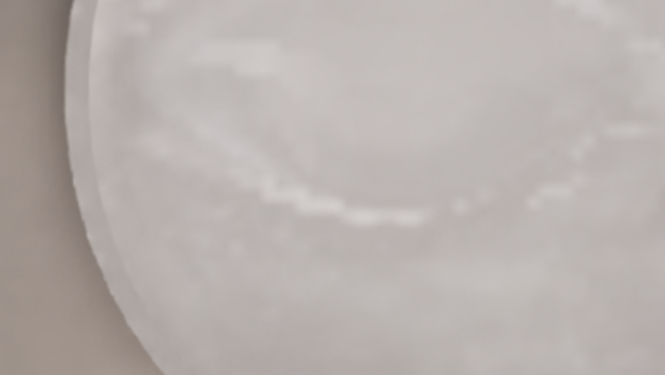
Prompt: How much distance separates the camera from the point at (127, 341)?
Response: 24.4 centimeters.

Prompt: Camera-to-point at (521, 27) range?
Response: 24.4 centimeters.

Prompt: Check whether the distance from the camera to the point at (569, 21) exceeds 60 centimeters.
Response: No.

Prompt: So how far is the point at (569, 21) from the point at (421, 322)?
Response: 5.1 centimeters.

